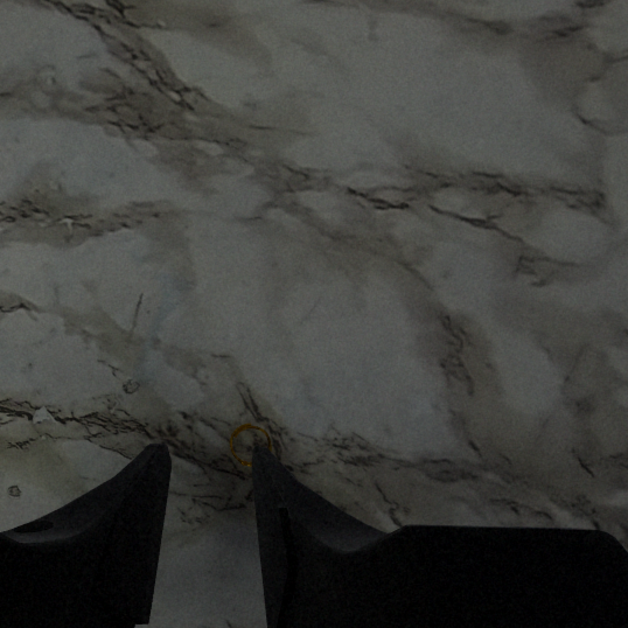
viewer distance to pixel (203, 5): 20 centimetres
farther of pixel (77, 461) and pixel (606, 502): pixel (606, 502)
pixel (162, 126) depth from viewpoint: 19 centimetres
